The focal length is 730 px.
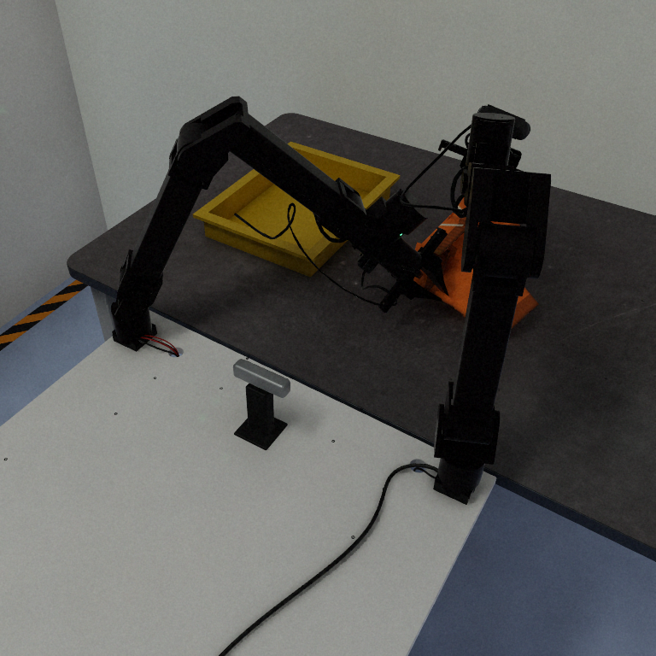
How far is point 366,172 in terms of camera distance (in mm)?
1588

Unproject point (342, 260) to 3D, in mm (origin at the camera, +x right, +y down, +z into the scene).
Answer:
(30, -133, 1436)

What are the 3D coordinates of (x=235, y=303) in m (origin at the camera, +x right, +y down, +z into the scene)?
(-0.171, -0.045, 1.336)

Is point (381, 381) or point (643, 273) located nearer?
point (381, 381)

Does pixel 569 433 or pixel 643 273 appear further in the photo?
pixel 643 273

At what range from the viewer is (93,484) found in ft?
3.38

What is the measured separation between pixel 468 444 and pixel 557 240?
66.7 centimetres

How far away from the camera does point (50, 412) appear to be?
1.13 metres

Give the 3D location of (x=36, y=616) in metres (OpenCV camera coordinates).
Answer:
(-0.354, 0.350, 0.882)

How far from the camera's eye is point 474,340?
0.87 metres

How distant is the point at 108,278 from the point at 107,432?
1.284 feet

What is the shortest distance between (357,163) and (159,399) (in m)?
0.74

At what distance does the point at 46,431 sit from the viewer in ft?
3.61

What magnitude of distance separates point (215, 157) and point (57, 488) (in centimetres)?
51.5

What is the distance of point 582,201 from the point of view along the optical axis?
161.0 cm

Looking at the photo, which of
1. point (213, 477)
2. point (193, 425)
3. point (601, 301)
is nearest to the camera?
point (213, 477)

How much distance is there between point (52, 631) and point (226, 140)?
66.3 cm

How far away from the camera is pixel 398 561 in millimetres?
951

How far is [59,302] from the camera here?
2.50 m

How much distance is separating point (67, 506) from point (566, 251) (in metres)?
1.04

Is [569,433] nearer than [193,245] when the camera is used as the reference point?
Yes

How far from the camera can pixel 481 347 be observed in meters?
0.88

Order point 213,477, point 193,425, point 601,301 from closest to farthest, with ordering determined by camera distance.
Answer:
1. point 213,477
2. point 193,425
3. point 601,301
